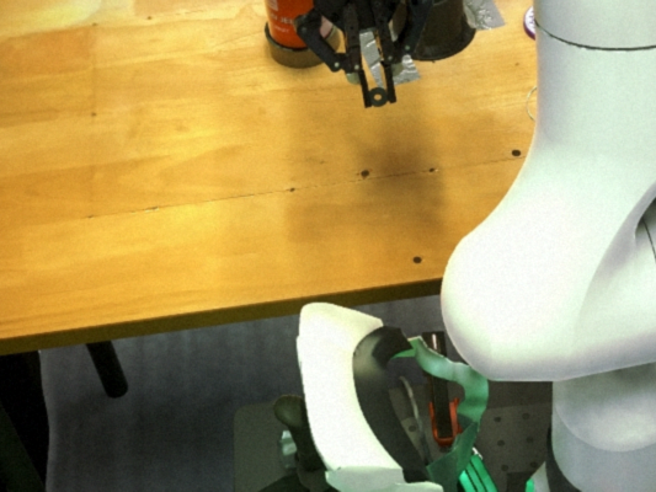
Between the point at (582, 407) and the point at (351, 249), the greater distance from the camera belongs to the point at (351, 249).
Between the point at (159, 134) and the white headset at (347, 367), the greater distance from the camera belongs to the point at (159, 134).
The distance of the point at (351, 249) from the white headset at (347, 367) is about 0.35 metres.
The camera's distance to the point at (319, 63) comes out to 1.63 metres.
